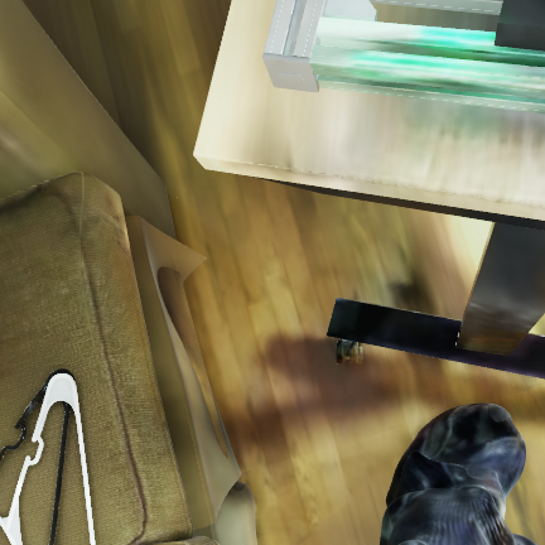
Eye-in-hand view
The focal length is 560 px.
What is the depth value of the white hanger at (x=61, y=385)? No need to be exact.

0.82 meters

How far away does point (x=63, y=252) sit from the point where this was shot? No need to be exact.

0.88 meters

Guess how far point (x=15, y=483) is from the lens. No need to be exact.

0.80 meters

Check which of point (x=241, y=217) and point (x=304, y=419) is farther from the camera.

point (x=241, y=217)

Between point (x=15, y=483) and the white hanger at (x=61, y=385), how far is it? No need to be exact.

0.16 meters

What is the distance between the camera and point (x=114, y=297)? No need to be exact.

0.88 meters

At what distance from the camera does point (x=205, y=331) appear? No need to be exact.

1.32 meters

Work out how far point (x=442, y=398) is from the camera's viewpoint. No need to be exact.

1.13 meters

